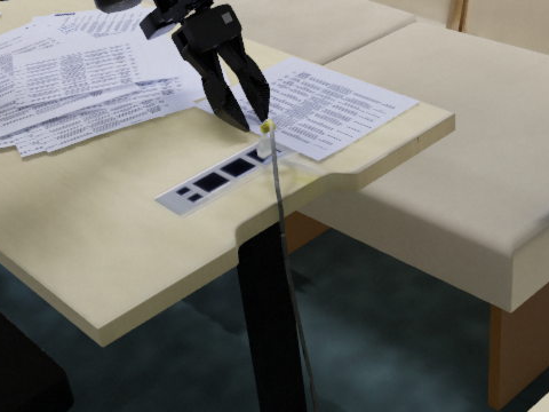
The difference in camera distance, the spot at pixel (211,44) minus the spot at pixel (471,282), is -40 cm.
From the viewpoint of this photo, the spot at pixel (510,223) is 165 cm away.
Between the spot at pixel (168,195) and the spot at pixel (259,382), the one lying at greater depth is the spot at pixel (259,382).
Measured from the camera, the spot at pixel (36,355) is 169 cm away.
